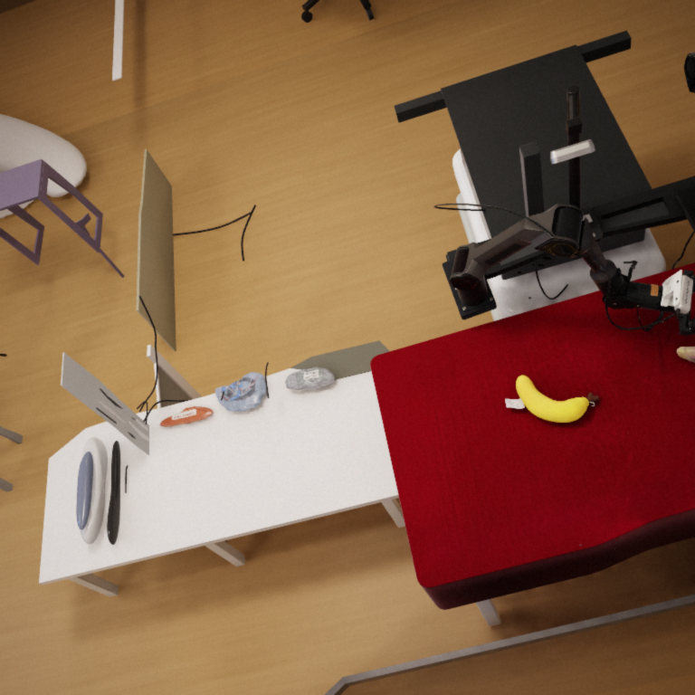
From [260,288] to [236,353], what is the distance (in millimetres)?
321

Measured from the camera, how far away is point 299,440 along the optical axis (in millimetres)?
2331

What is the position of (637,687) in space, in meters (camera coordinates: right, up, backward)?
(0.806, -0.944, -2.058)

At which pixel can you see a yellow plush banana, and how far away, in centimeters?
(569, 413), 167.1 centimeters

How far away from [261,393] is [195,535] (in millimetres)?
490

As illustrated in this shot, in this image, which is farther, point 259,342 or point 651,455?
point 259,342

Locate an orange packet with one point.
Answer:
(189, 418)

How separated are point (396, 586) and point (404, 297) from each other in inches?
44.04

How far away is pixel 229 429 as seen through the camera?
2421mm

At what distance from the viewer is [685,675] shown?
2.04 meters

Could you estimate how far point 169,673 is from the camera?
7.951ft

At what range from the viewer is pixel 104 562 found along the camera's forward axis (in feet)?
7.54

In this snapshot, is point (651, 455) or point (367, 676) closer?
point (651, 455)

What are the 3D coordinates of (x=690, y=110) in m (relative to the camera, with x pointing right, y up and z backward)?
(1.401, 0.965, -3.023)

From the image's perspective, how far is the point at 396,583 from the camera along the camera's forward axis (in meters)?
2.38

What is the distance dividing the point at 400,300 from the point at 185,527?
1.21 m

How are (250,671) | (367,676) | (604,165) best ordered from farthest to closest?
(250,671), (367,676), (604,165)

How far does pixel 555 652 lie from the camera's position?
2.16 meters

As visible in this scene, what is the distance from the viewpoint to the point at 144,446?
243.3 centimetres
